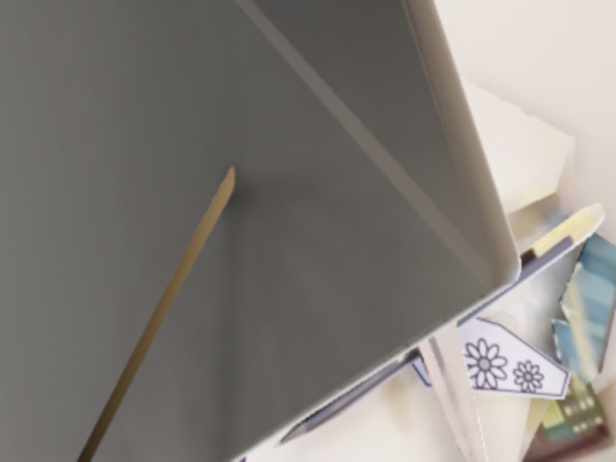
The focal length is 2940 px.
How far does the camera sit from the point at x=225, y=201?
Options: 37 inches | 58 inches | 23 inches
23 inches

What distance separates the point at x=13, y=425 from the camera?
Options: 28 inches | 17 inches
28 inches

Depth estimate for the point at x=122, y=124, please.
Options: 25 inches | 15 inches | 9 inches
25 inches

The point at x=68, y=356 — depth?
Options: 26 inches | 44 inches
26 inches

